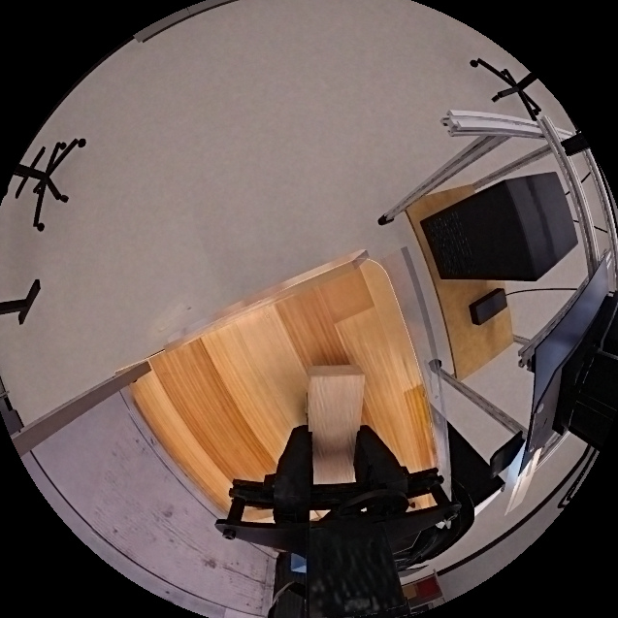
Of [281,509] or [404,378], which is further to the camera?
[404,378]

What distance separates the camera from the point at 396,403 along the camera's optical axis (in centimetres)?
15.6

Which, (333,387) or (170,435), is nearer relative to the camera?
(333,387)

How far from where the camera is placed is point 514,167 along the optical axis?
0.296 m

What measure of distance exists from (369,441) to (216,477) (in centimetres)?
17.3

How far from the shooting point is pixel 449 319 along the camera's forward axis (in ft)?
1.713

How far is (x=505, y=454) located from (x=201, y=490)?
377mm

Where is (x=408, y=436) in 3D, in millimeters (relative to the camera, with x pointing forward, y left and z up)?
(160, -87, -111)

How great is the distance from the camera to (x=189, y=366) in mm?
151

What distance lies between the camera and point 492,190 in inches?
8.95

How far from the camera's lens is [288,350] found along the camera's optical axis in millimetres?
150

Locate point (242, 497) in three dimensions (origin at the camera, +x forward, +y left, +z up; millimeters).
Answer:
(70, 29, -81)

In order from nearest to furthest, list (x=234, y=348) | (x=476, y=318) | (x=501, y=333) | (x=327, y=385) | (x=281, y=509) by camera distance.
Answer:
(x=281, y=509)
(x=327, y=385)
(x=234, y=348)
(x=476, y=318)
(x=501, y=333)

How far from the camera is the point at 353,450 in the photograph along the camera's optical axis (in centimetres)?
11.1

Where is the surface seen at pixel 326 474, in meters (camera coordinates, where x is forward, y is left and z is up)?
(0.114, -0.011, -0.104)

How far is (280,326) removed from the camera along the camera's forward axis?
14.8cm

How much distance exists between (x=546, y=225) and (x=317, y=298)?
413mm

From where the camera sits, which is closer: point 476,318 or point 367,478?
point 367,478

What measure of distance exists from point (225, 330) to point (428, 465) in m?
0.231

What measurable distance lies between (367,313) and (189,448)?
19.9 cm

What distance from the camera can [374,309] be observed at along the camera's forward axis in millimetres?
147

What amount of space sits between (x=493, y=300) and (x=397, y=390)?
1.844ft

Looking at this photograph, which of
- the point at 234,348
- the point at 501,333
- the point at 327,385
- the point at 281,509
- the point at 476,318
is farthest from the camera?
the point at 501,333
